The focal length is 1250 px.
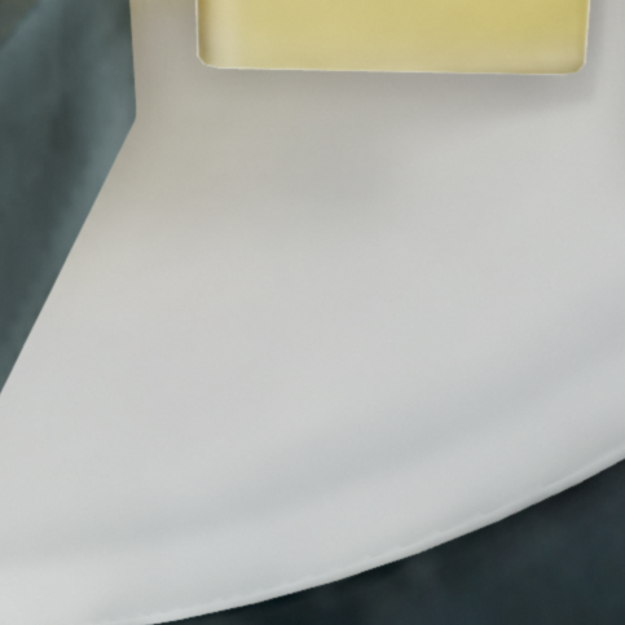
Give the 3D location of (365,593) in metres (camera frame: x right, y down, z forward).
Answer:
(0.007, 0.035, 0.159)

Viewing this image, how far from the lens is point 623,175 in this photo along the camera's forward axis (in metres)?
0.13

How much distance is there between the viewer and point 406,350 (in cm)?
14.0

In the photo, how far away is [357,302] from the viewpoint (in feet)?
0.45

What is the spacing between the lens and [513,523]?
15.3 centimetres

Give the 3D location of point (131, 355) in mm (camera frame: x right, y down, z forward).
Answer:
(-20, 5, 142)

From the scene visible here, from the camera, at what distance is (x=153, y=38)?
0.405 feet

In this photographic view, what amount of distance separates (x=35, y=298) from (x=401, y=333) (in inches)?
2.47

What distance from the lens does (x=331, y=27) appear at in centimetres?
10.6

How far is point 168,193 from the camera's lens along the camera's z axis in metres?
0.13

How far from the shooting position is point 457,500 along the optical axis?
0.15 m

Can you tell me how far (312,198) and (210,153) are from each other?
0.038ft

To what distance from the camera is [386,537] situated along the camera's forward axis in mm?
153

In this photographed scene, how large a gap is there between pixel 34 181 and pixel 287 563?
0.282 feet

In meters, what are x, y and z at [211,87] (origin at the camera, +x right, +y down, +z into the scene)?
(-0.010, -0.023, 0.126)
